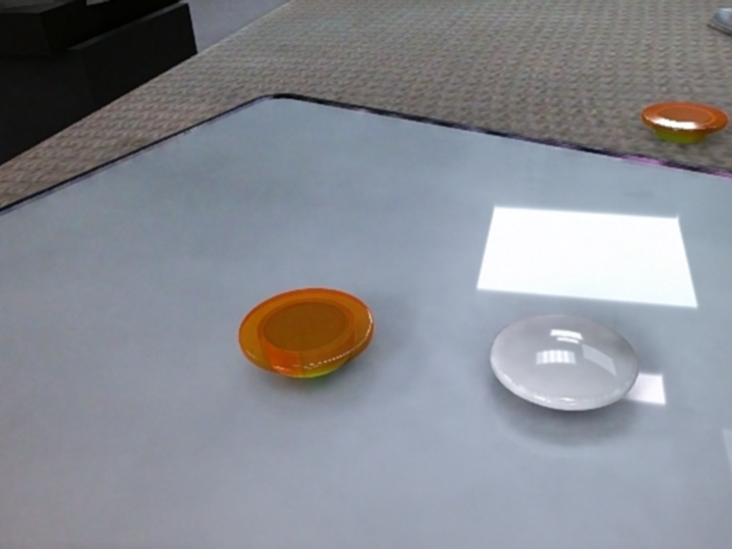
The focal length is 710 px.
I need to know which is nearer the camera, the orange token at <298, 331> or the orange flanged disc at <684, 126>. the orange token
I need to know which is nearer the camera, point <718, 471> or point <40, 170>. point <718, 471>
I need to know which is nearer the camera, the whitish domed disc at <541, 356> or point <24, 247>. the whitish domed disc at <541, 356>
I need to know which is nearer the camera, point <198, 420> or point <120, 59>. point <198, 420>
